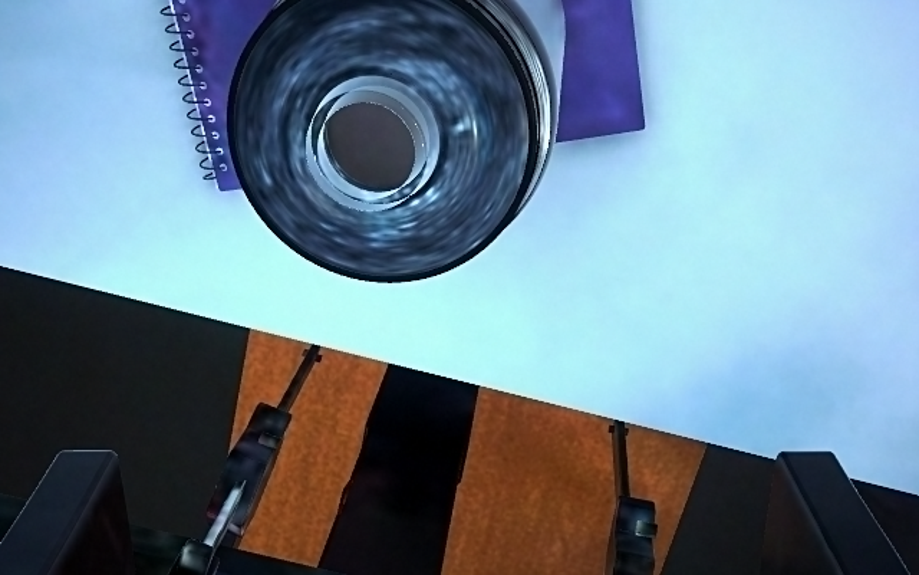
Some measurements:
In the wrist camera image, the vertical offset of the spot at pixel column 493, row 89 from the gripper's pointing line is 3.3 centimeters up.
The remaining forward travel before the fingers are even with the spot at pixel column 800, row 288 is 32.5 centimeters.
Compared with the fingertips, the spot at pixel column 20, row 112 sits off to the side by 21.3 centimeters to the left.
Counting only the direction the gripper points, the spot at pixel column 20, row 112 is ahead of the jaw tips by 36.8 centimeters.
